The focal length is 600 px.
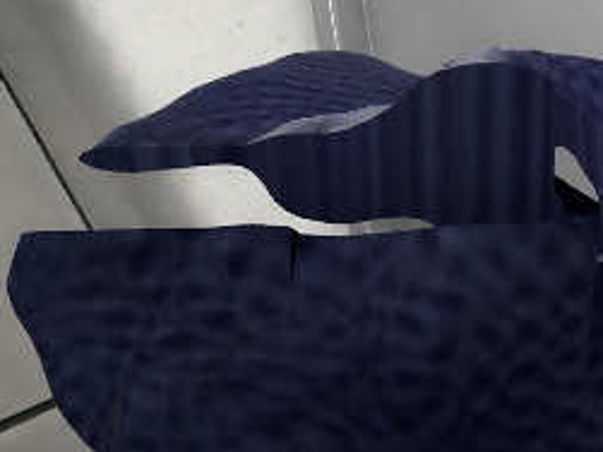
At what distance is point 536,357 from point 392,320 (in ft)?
0.072

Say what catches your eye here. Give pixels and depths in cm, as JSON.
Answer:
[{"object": "blue cloth", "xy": [438, 402], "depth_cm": 8.2}]

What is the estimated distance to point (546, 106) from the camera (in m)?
0.109

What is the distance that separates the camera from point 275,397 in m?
0.097

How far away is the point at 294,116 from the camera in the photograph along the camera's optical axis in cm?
14.0

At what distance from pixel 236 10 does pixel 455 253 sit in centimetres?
28.0

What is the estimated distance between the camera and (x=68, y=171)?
40.5 cm

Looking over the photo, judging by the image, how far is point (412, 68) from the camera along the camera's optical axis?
287mm

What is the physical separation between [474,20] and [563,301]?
0.724ft

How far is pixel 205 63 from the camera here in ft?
1.142

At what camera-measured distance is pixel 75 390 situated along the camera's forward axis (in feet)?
0.389

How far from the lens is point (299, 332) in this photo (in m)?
0.098

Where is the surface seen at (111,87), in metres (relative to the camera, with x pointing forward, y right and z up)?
(0.381, -0.096, 0.077)

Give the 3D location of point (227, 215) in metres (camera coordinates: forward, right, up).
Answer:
(0.355, -0.034, 0.006)
